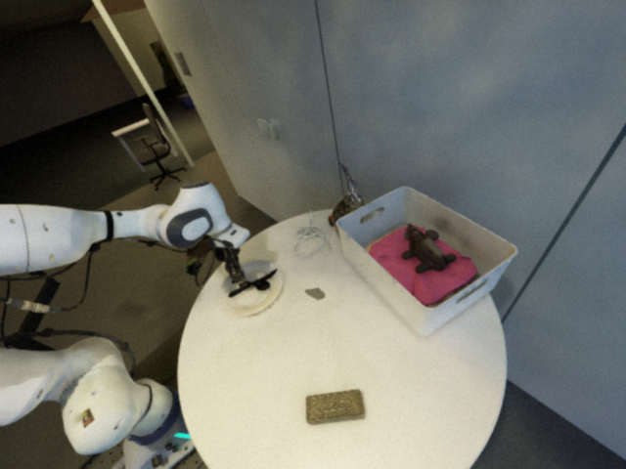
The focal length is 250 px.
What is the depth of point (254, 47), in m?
1.408
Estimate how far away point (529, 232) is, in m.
0.881
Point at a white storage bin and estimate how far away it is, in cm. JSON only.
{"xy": [403, 200], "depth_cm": 89.0}
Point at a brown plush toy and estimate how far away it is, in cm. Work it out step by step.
Position in the image: (429, 254)
Edges: (406, 228), (440, 270)
Size in the image = sqrt((440 - 406)^2 + (270 - 228)^2) = 54 px
Actual size ≈ 14.4 cm
Distance = focal length * actual size / size in the image = 250 * 14.4 / 54 = 66.7 cm
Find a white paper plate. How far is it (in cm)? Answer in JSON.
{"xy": [248, 305], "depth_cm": 82.4}
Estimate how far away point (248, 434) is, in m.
0.573
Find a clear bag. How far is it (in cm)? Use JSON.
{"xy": [354, 201], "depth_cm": 80.6}
